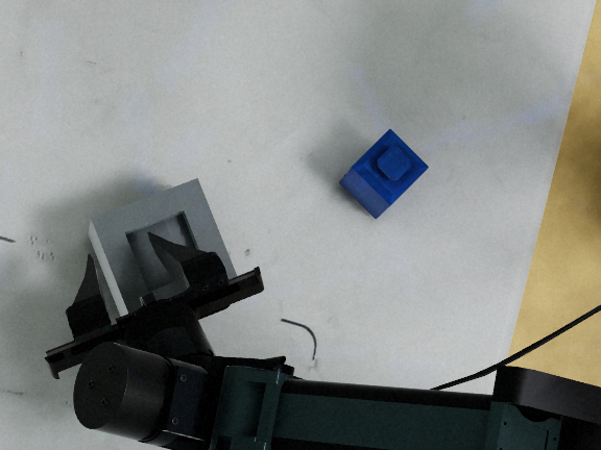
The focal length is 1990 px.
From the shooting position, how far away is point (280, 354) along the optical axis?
1639 millimetres

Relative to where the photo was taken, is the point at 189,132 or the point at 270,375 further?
the point at 189,132

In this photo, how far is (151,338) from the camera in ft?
4.72

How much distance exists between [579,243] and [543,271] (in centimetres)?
4.1

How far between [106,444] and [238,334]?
0.460ft

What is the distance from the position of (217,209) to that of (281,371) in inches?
13.51

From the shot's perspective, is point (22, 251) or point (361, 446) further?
point (22, 251)

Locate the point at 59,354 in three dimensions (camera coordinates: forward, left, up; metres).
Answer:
(1.473, 0.179, -0.097)

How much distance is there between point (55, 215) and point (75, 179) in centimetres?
3.4

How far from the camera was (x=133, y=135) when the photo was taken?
1652mm

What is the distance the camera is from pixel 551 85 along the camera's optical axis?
67.24 inches

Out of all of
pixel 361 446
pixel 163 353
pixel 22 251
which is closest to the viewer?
pixel 361 446

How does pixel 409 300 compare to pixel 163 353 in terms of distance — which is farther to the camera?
pixel 409 300

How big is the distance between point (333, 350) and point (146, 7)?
32.8 centimetres

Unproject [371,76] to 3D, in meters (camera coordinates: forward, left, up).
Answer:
(1.688, -0.061, 0.126)

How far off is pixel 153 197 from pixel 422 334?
0.860ft

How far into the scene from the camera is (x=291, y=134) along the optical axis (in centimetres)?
167.0

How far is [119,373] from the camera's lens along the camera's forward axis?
4.448 ft

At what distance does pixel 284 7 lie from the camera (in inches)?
66.43

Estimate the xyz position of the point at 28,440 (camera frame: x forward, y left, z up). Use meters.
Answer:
(1.601, 0.219, -0.174)

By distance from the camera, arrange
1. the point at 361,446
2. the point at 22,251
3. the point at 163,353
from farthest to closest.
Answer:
the point at 22,251, the point at 163,353, the point at 361,446

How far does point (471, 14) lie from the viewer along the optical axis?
1.71 meters

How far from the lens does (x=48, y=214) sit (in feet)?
5.36
